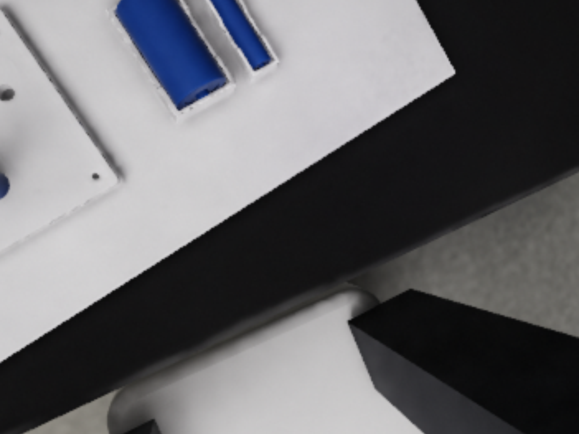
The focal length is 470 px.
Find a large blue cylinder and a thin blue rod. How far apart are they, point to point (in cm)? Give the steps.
Large blue cylinder: at (154, 33), depth ≈ 24.9 cm
Thin blue rod: at (225, 9), depth ≈ 27.6 cm
Gap in the image plane ≈ 4.0 cm
Depth gap = 27.6 − 24.9 = 2.7 cm
Distance = √(gap in the image plane² + depth gap²) = √(4.0² + 2.7²) = 4.8 cm
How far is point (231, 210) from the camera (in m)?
0.290
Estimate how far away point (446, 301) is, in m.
0.762
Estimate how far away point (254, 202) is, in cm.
30.1
